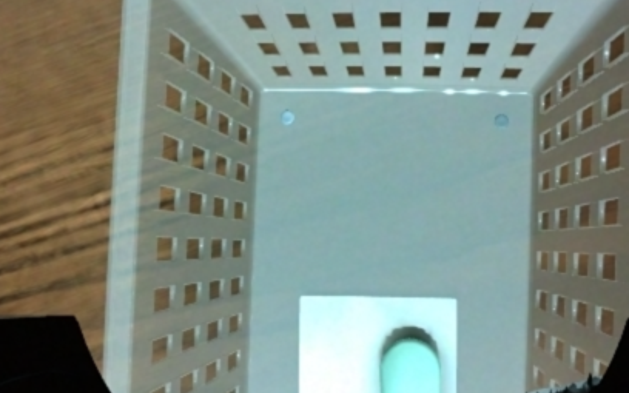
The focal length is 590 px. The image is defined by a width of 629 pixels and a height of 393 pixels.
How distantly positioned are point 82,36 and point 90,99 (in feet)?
0.085

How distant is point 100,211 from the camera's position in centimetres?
24.1

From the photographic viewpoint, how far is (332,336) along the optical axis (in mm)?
219

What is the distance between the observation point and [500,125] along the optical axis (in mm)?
216

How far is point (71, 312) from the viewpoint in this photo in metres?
0.240

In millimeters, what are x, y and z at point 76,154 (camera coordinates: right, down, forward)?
(-95, -16, 245)

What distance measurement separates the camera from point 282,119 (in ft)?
0.752

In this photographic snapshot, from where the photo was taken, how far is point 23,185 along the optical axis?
248 millimetres

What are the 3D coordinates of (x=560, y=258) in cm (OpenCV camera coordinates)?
(9.1, 2.3, 21.1)

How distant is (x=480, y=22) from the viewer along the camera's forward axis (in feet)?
0.732

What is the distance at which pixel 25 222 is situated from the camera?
246 millimetres

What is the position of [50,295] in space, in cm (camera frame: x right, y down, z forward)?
(-10.6, 4.0, 24.2)

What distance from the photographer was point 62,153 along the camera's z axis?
246 mm

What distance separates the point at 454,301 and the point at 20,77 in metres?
0.195
